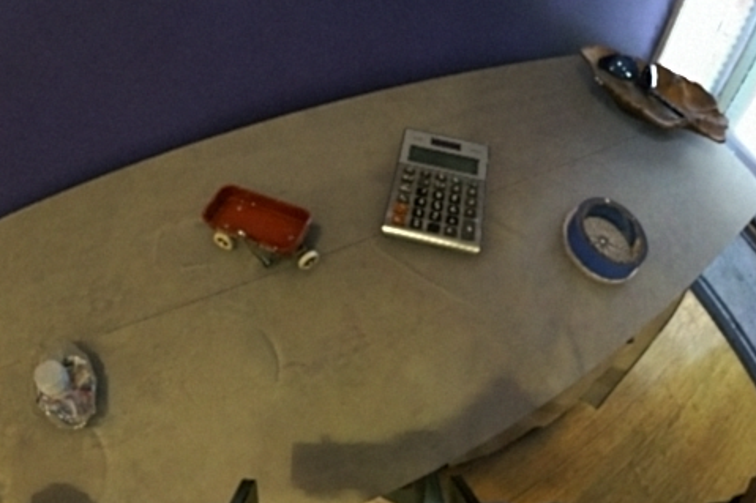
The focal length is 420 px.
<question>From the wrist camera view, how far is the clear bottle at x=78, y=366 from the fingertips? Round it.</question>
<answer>27 centimeters</answer>
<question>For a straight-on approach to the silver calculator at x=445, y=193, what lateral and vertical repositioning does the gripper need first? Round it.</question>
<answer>11 centimeters right and 20 centimeters up</answer>
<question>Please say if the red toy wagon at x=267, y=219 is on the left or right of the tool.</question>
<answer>Left</answer>
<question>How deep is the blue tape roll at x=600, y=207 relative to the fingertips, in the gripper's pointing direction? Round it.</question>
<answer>21 centimeters</answer>
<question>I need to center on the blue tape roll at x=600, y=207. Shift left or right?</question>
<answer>Right</answer>
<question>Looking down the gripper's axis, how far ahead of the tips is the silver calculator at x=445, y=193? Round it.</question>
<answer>23 centimeters</answer>
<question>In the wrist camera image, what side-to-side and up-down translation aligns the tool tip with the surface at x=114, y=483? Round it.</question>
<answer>19 centimeters left and 7 centimeters down</answer>
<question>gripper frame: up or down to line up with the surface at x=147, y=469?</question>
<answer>Down</answer>
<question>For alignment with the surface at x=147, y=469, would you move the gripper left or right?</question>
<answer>Left</answer>
